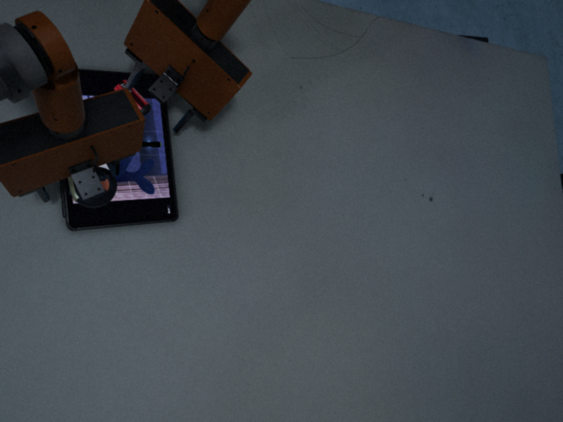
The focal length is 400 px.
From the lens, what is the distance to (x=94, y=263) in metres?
0.617

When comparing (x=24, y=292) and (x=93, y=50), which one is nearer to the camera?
(x=24, y=292)

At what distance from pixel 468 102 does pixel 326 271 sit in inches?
25.03

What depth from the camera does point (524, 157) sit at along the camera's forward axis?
114.7 centimetres

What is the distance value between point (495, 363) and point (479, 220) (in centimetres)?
36.5

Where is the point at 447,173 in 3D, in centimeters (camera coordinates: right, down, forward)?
(41.8, -9.5, 99.5)

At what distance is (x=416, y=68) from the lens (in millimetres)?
983

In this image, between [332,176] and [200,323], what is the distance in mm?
395

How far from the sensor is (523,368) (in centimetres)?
105.3

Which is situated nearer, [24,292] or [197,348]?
[24,292]

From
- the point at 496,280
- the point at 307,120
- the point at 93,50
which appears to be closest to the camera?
the point at 93,50

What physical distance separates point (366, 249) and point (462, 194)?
1.127ft

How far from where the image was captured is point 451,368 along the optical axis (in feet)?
3.069

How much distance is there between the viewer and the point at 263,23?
79.7cm

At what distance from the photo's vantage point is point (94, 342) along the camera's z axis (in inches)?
23.90

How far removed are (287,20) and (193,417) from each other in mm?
777

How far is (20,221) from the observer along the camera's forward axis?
1.900ft

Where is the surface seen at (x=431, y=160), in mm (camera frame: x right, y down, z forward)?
(369, -124, 974)

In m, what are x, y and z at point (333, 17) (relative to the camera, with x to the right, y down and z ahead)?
(0.115, -0.431, 0.880)

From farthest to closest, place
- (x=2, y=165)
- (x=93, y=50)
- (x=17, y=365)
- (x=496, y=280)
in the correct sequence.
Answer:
(x=496, y=280)
(x=93, y=50)
(x=17, y=365)
(x=2, y=165)

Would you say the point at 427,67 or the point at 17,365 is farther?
the point at 427,67

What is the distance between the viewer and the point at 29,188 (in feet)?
1.508

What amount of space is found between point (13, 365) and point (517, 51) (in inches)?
56.32
